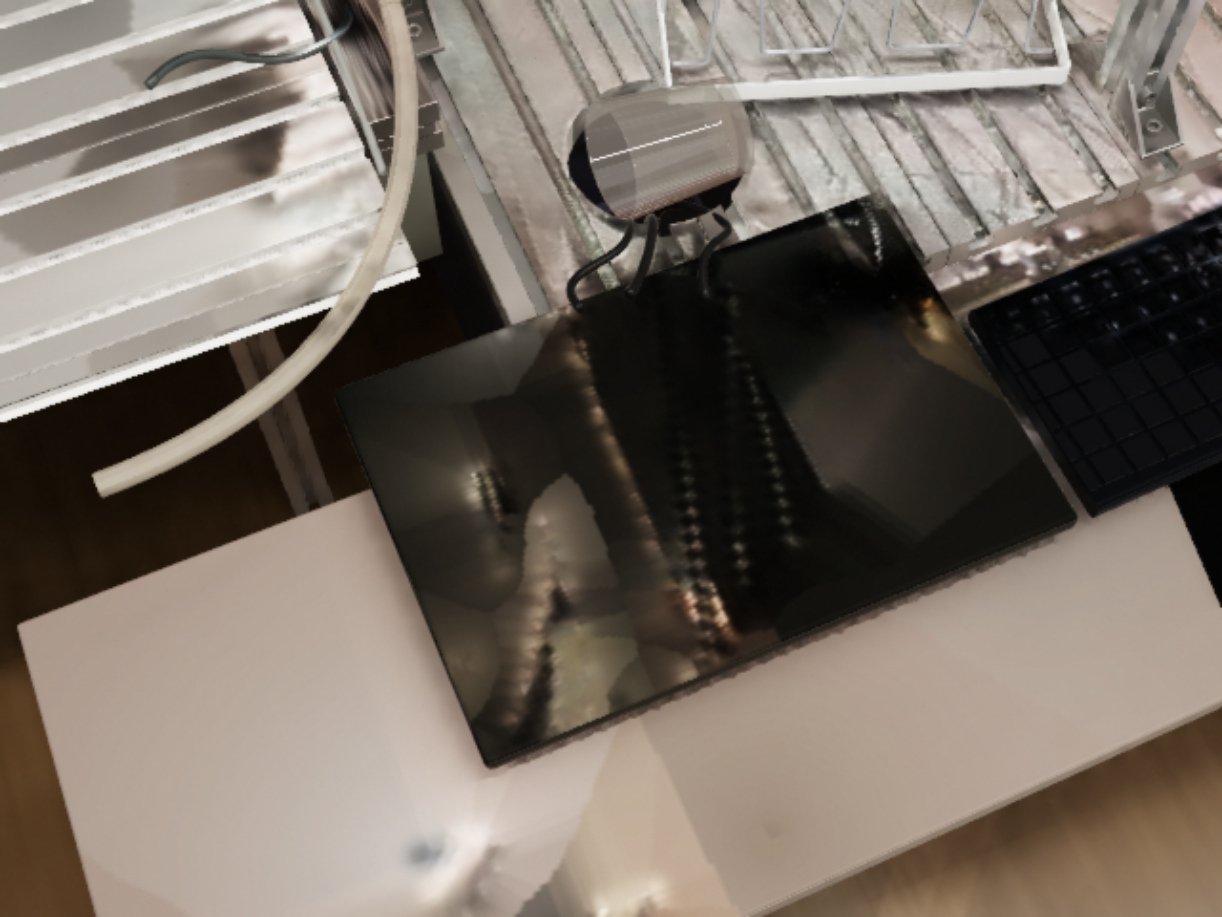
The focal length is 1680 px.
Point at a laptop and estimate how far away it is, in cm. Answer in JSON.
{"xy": [499, 467], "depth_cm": 84.4}
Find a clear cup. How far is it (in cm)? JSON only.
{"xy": [650, 149], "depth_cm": 90.8}
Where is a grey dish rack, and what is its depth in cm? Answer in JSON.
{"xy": [800, 86], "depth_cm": 95.4}
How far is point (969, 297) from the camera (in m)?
0.920
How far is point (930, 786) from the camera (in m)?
0.794
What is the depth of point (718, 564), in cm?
81.9
